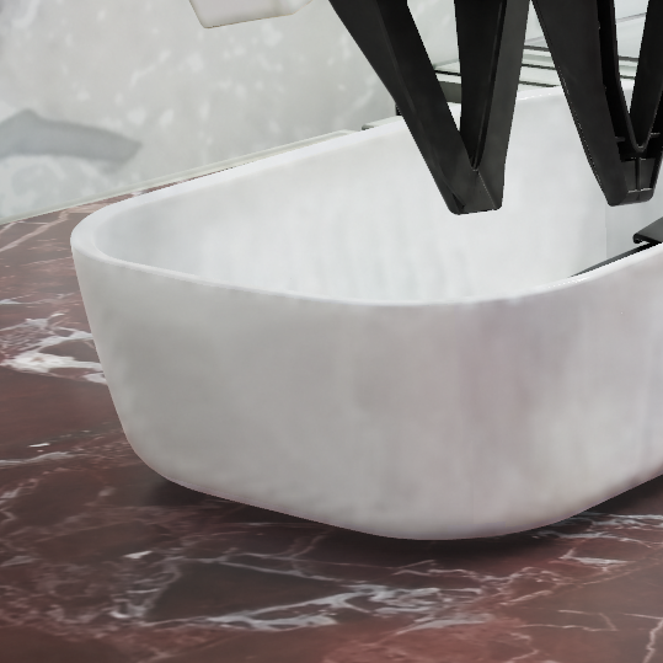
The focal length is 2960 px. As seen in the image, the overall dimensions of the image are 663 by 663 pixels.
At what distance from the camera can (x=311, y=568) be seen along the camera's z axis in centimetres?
69.8

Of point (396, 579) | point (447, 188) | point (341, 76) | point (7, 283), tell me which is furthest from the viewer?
point (341, 76)

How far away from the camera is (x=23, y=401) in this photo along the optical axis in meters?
0.853

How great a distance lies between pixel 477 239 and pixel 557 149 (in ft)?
0.135

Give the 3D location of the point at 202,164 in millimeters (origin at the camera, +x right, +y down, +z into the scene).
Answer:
(-54, -71, 1247)

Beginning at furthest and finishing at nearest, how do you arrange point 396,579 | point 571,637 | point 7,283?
point 7,283 > point 396,579 > point 571,637

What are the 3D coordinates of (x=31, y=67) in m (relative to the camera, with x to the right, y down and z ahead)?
(-0.120, -0.106, 1.182)

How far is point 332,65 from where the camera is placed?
1287 millimetres

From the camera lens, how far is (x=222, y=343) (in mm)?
706

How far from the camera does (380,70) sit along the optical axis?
736mm

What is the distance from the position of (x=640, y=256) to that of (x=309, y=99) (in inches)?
23.63

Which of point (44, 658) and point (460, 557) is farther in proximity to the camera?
point (460, 557)

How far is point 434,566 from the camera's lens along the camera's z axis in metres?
0.693

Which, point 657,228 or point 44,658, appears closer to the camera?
point 44,658

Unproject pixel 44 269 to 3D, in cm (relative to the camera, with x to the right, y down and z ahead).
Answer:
(-9.8, -2.1, 100.7)

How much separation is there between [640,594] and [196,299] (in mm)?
128

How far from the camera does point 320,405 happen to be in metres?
0.694

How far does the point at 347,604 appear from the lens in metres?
0.673

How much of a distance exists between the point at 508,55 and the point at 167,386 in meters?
0.123

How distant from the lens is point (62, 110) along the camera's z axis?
119.5 cm

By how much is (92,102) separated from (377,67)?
0.481 metres

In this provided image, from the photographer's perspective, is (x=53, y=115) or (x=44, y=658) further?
(x=53, y=115)

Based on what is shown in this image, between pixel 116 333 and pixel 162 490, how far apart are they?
5.0 centimetres
